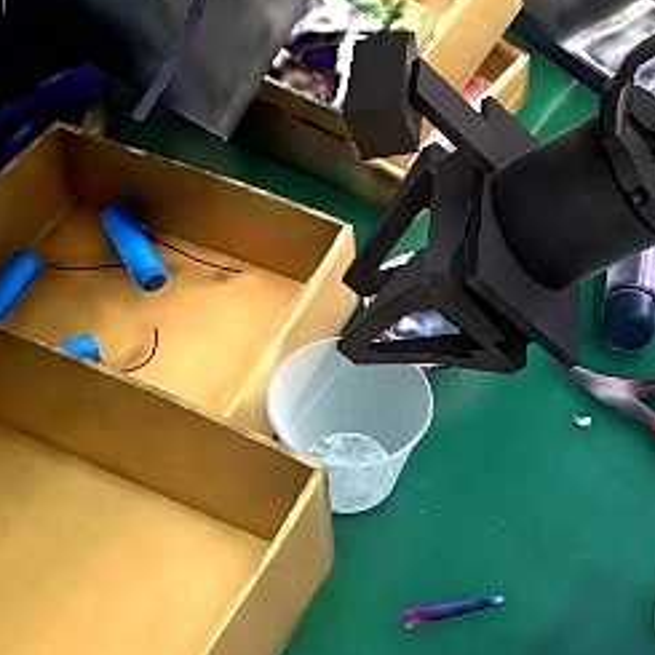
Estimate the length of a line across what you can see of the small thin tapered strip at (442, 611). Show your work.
Physical size ~ 4.6 cm
Edge pixels: (403, 619), (502, 600)
Size in the image = sqrt((502 - 403)**2 + (619 - 600)**2) = 101 px
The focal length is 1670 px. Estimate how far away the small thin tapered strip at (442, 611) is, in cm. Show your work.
Distance = focal length * physical size / size in the image = 1670 * 4.6 / 101 = 76.1 cm
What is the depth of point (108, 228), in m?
0.869
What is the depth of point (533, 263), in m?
0.655
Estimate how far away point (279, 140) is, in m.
0.915
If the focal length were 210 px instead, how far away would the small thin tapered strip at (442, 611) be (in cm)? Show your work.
Distance = focal length * physical size / size in the image = 210 * 4.6 / 101 = 9.6 cm
